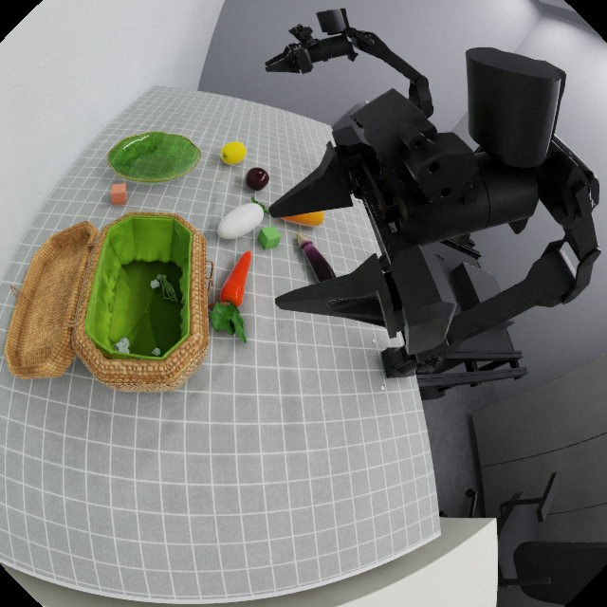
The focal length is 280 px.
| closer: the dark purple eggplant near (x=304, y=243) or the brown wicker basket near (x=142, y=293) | The brown wicker basket |
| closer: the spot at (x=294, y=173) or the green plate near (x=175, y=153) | The green plate near (x=175, y=153) |
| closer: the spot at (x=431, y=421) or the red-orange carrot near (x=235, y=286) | The red-orange carrot near (x=235, y=286) |
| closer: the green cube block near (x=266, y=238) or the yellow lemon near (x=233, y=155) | The green cube block |
